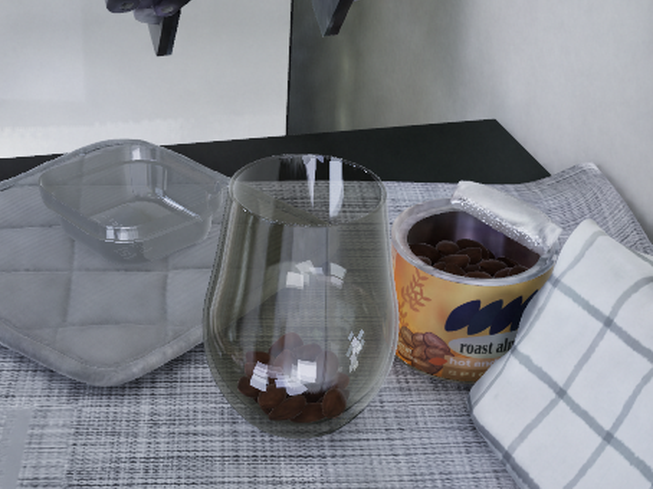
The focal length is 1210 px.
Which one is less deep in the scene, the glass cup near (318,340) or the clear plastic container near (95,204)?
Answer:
glass cup
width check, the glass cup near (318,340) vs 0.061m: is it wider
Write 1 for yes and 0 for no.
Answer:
1
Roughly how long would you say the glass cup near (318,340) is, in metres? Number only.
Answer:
0.130
